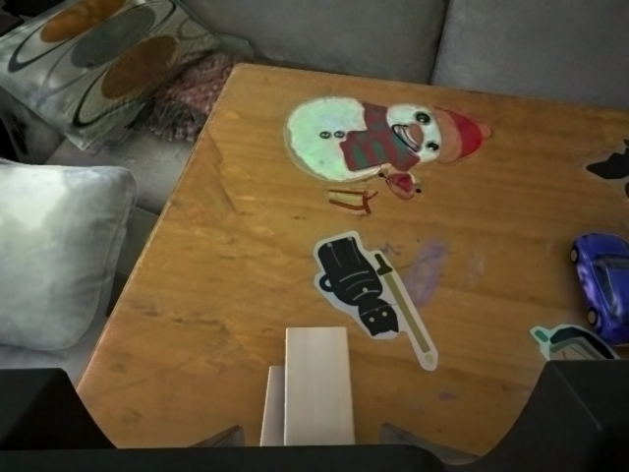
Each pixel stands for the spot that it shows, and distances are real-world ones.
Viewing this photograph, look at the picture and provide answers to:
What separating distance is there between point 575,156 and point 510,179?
0.190 ft

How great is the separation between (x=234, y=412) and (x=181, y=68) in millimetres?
1132

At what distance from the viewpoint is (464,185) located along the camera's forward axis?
0.315 metres

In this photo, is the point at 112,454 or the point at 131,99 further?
the point at 131,99

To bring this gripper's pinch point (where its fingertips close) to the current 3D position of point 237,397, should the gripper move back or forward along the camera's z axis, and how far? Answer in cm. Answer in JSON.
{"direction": "forward", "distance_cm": 7.2}

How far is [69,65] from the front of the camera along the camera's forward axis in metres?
1.002

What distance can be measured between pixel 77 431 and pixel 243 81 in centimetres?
36.2

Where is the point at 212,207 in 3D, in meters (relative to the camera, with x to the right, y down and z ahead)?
(-0.066, -0.018, 0.299)

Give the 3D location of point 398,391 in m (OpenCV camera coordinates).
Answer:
(0.042, 0.077, 0.230)

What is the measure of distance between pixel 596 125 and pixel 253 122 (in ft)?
0.861

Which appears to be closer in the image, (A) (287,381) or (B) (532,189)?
(A) (287,381)

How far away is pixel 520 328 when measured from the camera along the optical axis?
25.1 centimetres

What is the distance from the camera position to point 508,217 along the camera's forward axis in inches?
11.74

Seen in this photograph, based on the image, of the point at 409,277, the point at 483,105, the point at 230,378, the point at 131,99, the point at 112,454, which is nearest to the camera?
the point at 112,454

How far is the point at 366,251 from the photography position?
28.1 cm

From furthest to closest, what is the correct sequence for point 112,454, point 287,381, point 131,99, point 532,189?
point 131,99
point 532,189
point 287,381
point 112,454

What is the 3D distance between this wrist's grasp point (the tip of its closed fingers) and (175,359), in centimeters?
10.9

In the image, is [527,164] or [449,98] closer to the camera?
[527,164]

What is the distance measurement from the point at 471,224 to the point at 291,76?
0.197 meters

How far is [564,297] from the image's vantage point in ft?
0.864

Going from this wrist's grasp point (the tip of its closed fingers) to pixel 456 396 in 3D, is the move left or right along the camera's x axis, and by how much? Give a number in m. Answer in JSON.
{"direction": "right", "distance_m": 0.071}

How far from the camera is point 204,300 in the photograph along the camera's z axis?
259 millimetres

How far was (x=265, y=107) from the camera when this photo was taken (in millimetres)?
362

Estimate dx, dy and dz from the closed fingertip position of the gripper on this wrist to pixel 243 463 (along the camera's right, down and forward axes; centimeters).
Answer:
(-0.5, -4.7, -11.5)

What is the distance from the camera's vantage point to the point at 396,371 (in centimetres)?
23.6

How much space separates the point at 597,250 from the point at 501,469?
24.2 centimetres

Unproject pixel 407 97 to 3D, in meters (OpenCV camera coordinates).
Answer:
(0.075, -0.111, 0.372)
